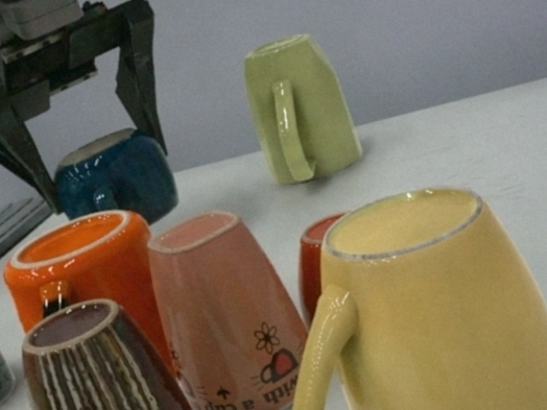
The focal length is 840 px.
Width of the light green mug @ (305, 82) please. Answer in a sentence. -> A grasp on the light green mug @ (305, 82) requires a jaw opening of about 3.2 in.
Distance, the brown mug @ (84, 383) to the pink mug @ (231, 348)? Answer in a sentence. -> The brown mug @ (84, 383) and the pink mug @ (231, 348) are 3.3 in apart.
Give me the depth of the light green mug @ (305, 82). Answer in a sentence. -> The light green mug @ (305, 82) sits 27.1 in from the camera.
